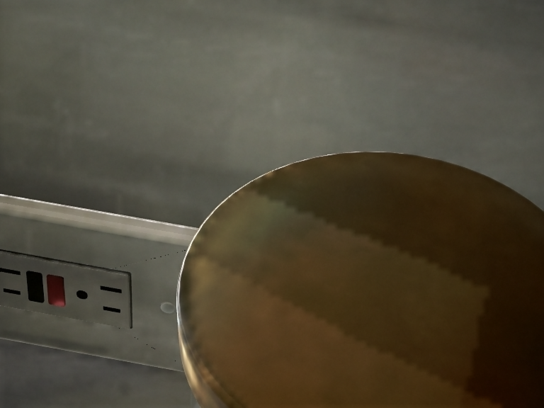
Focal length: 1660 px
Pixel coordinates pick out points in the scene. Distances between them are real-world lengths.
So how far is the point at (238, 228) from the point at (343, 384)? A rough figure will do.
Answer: 6 cm
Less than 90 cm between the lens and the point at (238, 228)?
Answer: Yes
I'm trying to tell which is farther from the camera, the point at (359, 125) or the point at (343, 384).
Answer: Probably the point at (359, 125).
